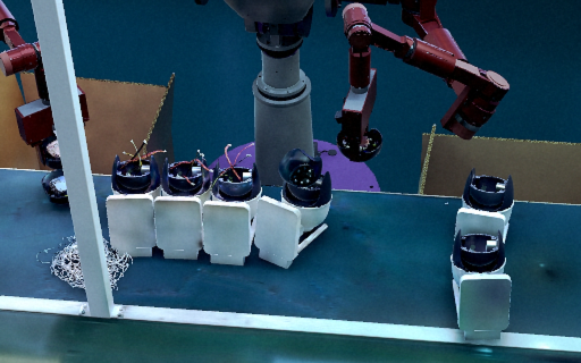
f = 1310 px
Prompt: I wonder if the spot at [326, 79] is further away from the camera than the spot at [238, 172].
Response: yes

Prompt: distance from camera to the dark rounded cover at [375, 144]?
Response: 2.97 m

Prompt: Quick one: the spot at [368, 150] nearer the lens than the spot at [312, 77]?
Response: yes

